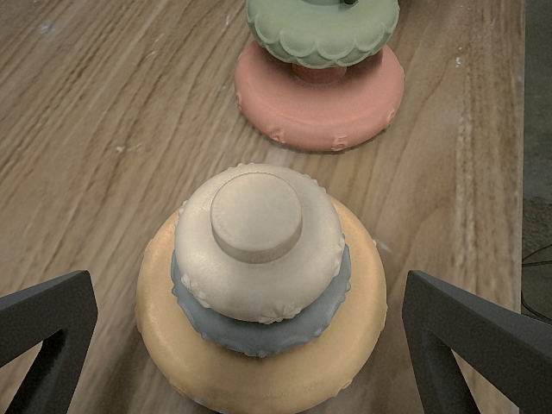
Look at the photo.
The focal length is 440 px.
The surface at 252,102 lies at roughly 0.205m from the camera.
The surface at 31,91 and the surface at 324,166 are 0.163m apart.
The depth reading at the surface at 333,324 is 0.149m.
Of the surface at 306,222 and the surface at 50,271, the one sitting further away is the surface at 50,271.
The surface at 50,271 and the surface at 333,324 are 0.118m apart.
